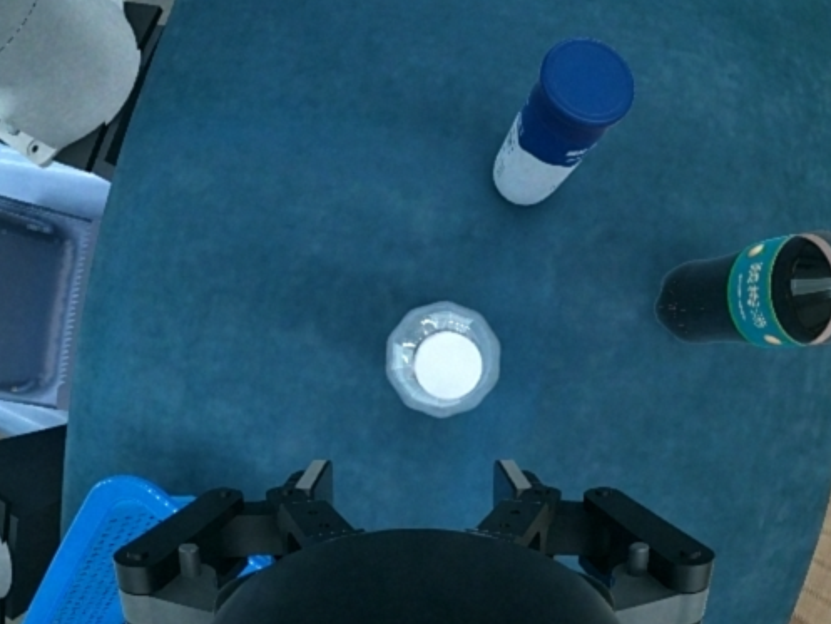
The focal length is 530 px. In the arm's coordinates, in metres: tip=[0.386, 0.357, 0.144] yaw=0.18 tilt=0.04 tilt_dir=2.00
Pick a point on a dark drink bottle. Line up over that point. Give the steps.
Dark drink bottle: at (773, 310)
Spot straight below the gripper: (414, 408)
Gap right in the image ≈ 0.188 m
Gap up in the image ≈ 0.064 m
Image right, in the arm's axes = (cos(yaw), sin(yaw)) = (cos(0.18), sin(0.18)) = (0.984, 0.179)
Image up, in the arm's axes = (-sin(yaw), cos(yaw)) = (-0.179, 0.984)
Move = gap right × image right + gap up × image up = 0.188 × (0.984, 0.179) + 0.064 × (-0.179, 0.984) = (0.174, 0.097) m
Target = tip + move = (0.386, 0.357) + (0.174, 0.097) = (0.560, 0.454) m
Length of the move = √(0.174² + 0.097²) = 0.199 m
Lined up before the move (within 0.02 m)? 0.199 ≥ 0.02, so no
